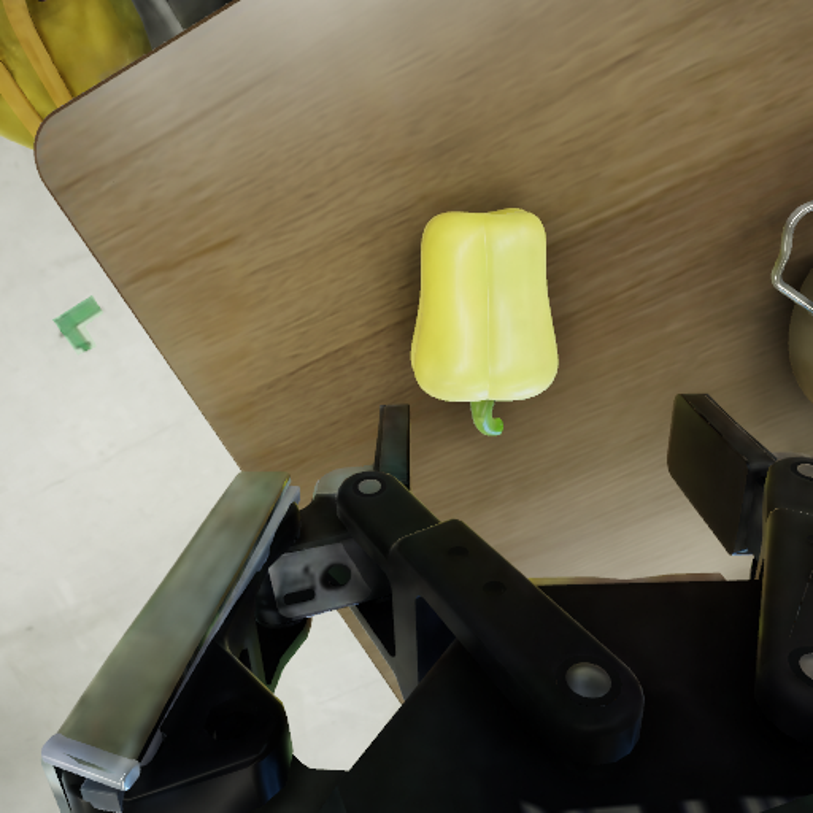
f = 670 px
Prompt: From the tips of the fingers, how far is it to pixel column 653, row 70 in cm? Answer in a sentence.
Response: Pixel column 653, row 70 lies roughly 11.7 cm from the fingertips.

Prompt: How far must the fingertips go to be at pixel column 647, row 42 in cm? Answer in a sentence.
Response: The distance from the fingertips to pixel column 647, row 42 is 12.2 cm.

Prompt: is it lined up with the yellow bell pepper within 2 cm or not
Return a boolean.
Response: false

Prompt: What is the distance that the fingertips are from pixel column 377, row 131 in cm? Answer in a sentence.
Response: From the fingertips, the distance to pixel column 377, row 131 comes to 10.6 cm.

Prompt: if the hand moves 2 cm straight ahead, does it still fall short of the yellow bell pepper
Return a boolean.
Response: true

